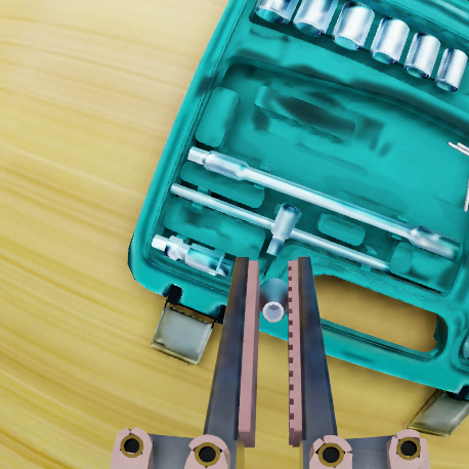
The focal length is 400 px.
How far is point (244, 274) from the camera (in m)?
0.124
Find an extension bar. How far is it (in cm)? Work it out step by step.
Location: (431, 238)
Edges: (189, 151), (458, 250)
Apparent size = √((458 − 189)² + (250 − 151)²) = 287 px
Actual size ≈ 14.2 cm
Distance = focal length × actual size / apparent size = 400 × 14.2 / 287 = 19.8 cm
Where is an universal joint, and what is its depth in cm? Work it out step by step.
Location: (208, 259)
Edges: (152, 240), (230, 269)
Apparent size = √((230 − 152)² + (269 − 240)²) = 83 px
Actual size ≈ 4.1 cm
Distance = focal length × actual size / apparent size = 400 × 4.1 / 83 = 19.8 cm
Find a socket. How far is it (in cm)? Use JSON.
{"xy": [456, 71], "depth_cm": 18.4}
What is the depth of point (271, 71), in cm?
20.0
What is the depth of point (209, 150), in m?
0.203
